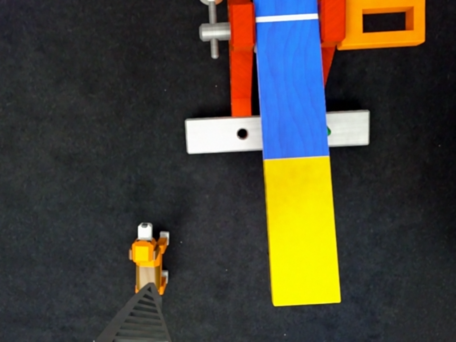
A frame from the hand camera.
Projected onto the approach axis, the distance from the fingertips to the dog seen at 146,260 comes to 46 millimeters.
Depth-wise, along the approach, the bar seen at 210,129 lies in front of the fingers by 70 millimeters.
Depth-wise, along the approach, the plank seen at 301,281 lies in front of the fingers by 13 millimeters.
